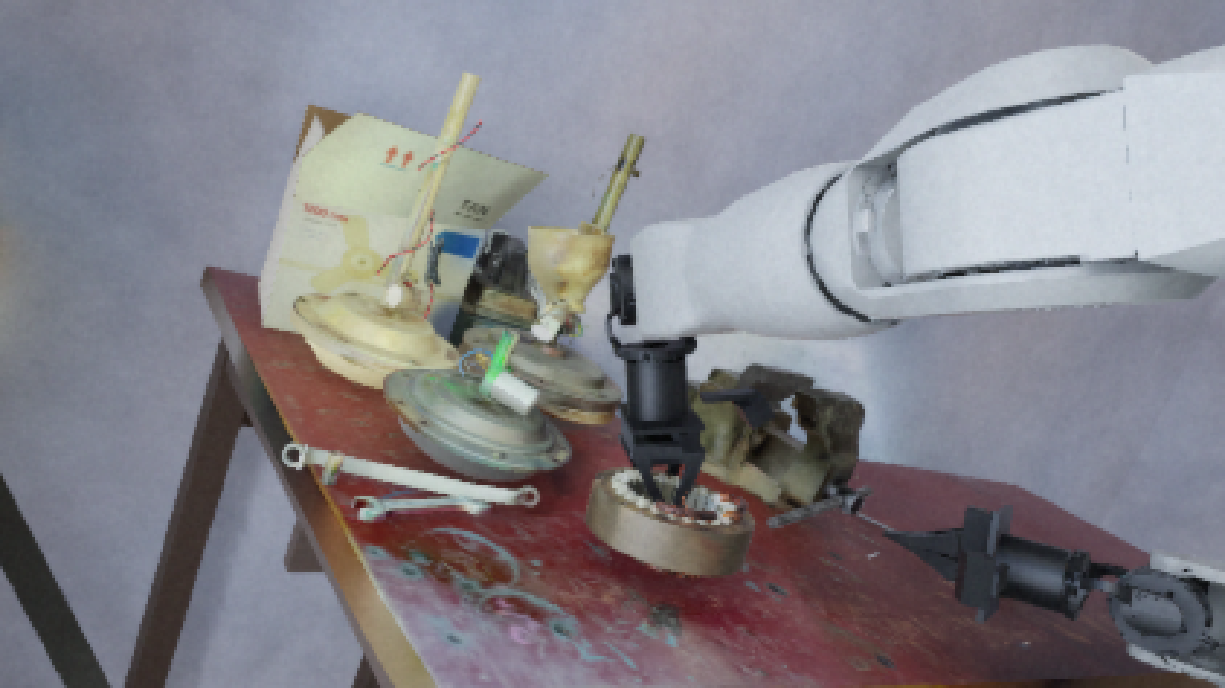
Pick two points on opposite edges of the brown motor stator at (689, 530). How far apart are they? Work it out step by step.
Physical size ≈ 13.8 cm
Edges: (589, 501), (748, 547)
Apparent size = sqrt((748 - 589)^2 + (547 - 501)^2) = 166 px
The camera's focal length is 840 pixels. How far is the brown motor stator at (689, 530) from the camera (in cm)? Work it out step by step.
Distance = focal length * physical size / apparent size = 840 * 13.8 / 166 = 69.8 cm
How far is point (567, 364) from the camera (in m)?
1.048
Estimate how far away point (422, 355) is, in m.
0.974
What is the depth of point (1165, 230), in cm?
28.2
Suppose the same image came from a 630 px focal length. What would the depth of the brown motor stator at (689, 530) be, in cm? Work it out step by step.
Distance = focal length * physical size / apparent size = 630 * 13.8 / 166 = 52.4 cm
